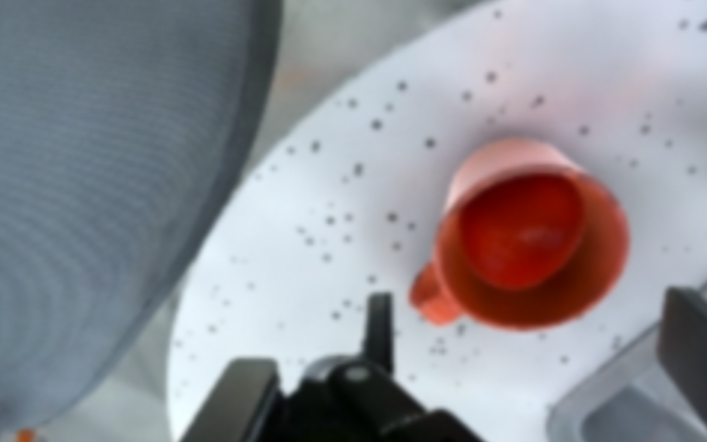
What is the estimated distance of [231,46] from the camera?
31.6 centimetres

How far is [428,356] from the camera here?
0.262 m

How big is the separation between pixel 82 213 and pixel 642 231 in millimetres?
290

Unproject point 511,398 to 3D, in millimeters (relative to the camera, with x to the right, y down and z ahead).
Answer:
(70, 78, 270)

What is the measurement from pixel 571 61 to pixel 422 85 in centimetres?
4.8

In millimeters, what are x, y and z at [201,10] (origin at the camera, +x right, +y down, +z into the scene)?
(-69, -96, 301)

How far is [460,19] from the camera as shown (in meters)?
0.198

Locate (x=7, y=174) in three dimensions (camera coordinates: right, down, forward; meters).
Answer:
(-0.183, -0.023, 0.348)

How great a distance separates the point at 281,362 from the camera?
0.884 ft

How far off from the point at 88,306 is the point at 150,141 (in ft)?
0.407

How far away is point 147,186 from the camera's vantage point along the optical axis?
0.353 meters

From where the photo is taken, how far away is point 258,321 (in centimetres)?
26.0

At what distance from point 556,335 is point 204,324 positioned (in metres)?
0.145

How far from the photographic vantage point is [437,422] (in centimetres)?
9.5

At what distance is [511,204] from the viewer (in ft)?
0.603

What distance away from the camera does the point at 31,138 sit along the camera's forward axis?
337 millimetres
